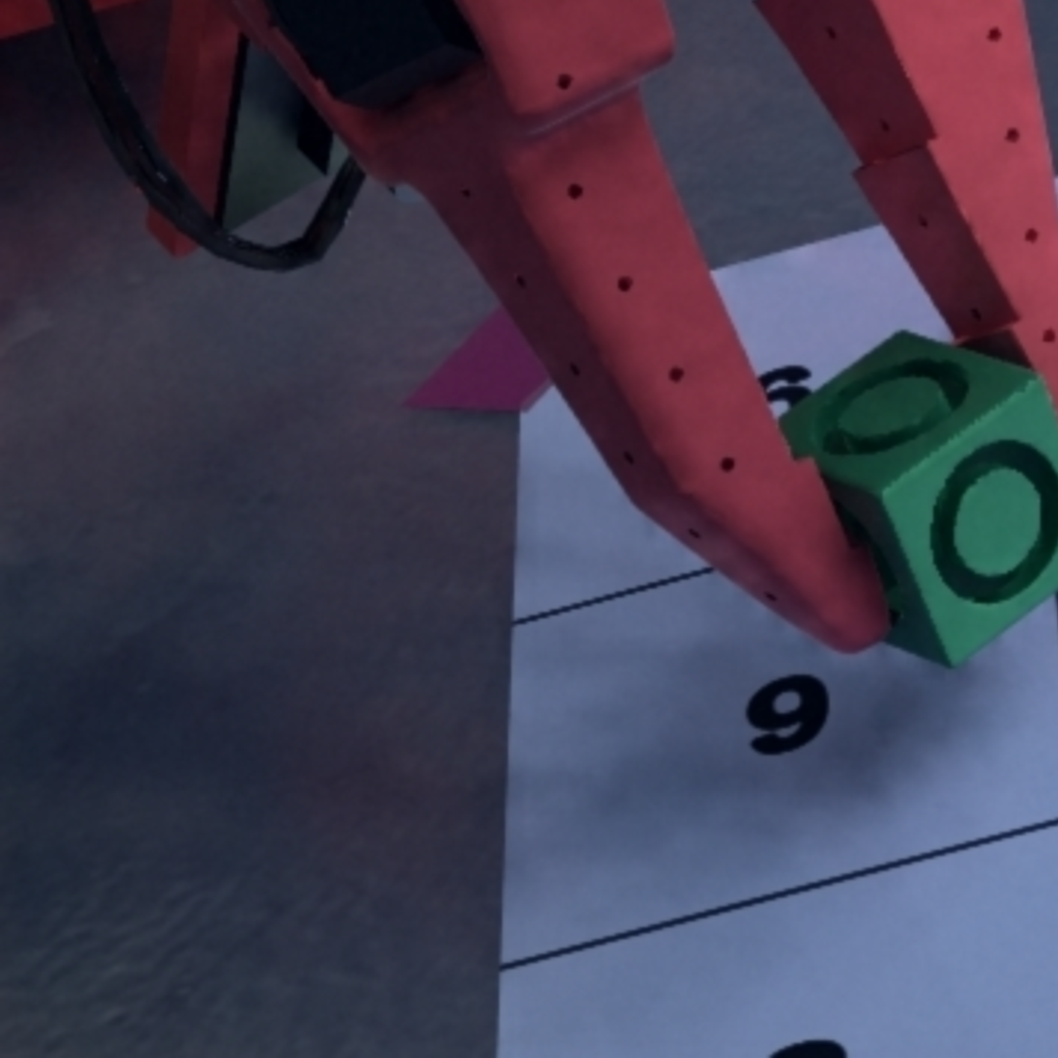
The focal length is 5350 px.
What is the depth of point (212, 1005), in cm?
53.9
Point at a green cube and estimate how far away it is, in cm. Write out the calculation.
Position in the image: (964, 432)
Opposite edges: (880, 341), (1018, 620)
Apparent size = √((1018 − 880)² + (620 − 341)²) = 311 px
True size ≈ 3.2 cm
Depth = focal length × true size ÷ apparent size = 5350 × 3.2 ÷ 311 = 55.0 cm
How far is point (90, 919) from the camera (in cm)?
55.8
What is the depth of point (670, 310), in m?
0.51
